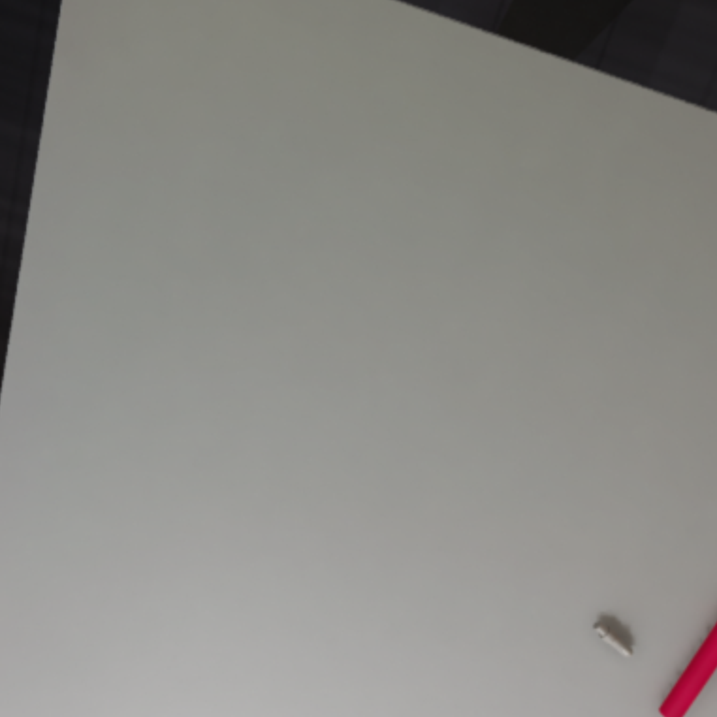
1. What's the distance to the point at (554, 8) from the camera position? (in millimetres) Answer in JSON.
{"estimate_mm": 409}
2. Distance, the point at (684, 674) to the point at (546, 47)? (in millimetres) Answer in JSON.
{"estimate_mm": 386}
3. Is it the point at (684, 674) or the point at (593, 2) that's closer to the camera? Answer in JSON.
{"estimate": "point at (684, 674)"}
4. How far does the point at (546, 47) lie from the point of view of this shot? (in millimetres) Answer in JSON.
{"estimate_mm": 467}
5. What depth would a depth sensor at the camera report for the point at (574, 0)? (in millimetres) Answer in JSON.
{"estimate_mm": 387}
